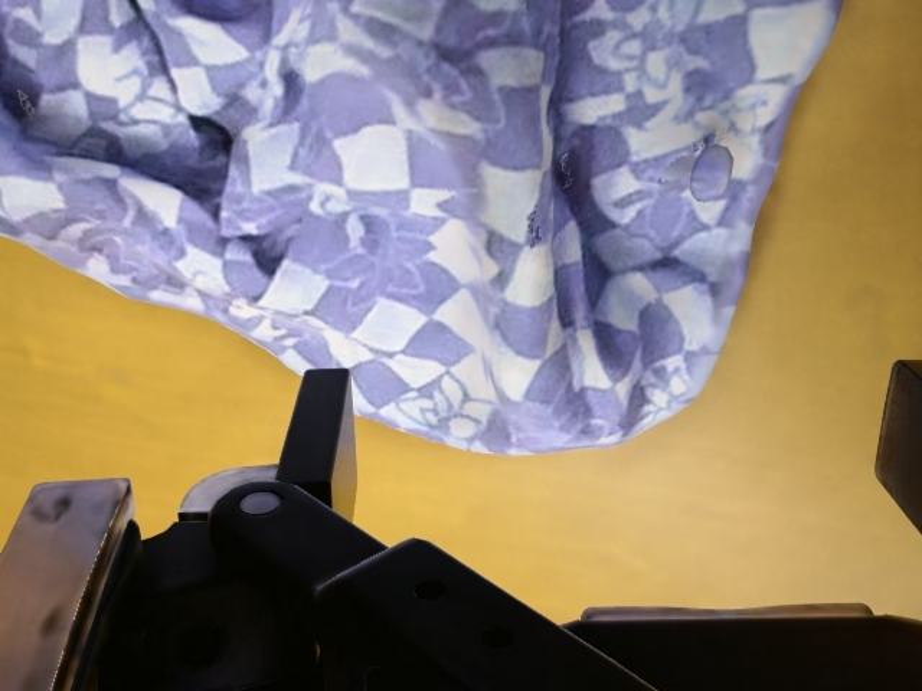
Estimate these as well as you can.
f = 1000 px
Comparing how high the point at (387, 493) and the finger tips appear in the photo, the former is lower.
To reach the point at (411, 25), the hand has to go left.
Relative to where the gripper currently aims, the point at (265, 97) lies 2.7in left and 1.4in up.
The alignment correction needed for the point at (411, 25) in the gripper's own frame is 1.3in left and 2.3in up.
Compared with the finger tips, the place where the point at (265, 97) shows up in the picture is higher.
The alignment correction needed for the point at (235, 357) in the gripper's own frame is 3.7in left and 2.1in down.
